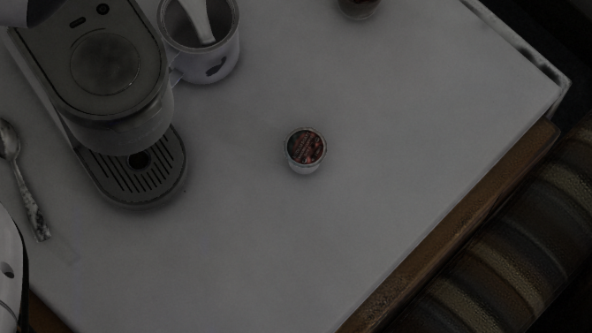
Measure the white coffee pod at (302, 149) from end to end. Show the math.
Physical span ≈ 5.0 cm
Edge pixels: (286, 158), (325, 139)
Span in pixels = √((325 - 286)² + (158 - 139)²) = 43 px
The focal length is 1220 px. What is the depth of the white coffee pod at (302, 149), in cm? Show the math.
Depth = focal length · physical span / span in pixels = 1220 · 5.0 / 43 = 141.9 cm
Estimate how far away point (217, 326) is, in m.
1.358
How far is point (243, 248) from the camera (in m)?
1.390
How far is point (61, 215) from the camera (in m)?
1.377
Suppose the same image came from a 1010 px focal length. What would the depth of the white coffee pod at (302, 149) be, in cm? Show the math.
Depth = focal length · physical span / span in pixels = 1010 · 5.0 / 43 = 117.4 cm
